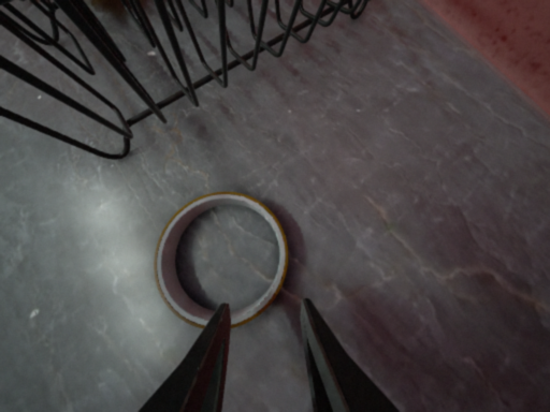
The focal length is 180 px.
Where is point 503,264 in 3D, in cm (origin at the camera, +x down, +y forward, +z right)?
(4.3, 13.6, 16.9)

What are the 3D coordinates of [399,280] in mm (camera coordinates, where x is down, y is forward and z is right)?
(54, 133, 89)

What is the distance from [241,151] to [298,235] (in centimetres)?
8.4

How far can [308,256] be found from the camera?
0.446ft

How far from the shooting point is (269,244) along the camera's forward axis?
138 mm

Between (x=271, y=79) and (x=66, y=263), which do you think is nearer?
(x=66, y=263)

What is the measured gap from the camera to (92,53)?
181 mm

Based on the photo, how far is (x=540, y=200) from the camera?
5.85 inches

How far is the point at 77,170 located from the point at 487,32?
0.414 m

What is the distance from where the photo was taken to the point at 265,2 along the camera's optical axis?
0.090 m

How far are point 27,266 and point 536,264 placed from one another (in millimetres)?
374

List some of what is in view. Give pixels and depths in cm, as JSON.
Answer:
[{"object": "black dish rack", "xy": [89, 28], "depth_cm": 5.8}]

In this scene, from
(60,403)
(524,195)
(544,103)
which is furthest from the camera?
(544,103)

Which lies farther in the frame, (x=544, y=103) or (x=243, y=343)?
(x=544, y=103)

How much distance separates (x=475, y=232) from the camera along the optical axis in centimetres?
14.1

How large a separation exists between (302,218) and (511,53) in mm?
274

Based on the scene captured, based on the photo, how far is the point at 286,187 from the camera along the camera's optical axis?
5.86 inches

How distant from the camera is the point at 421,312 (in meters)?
0.128
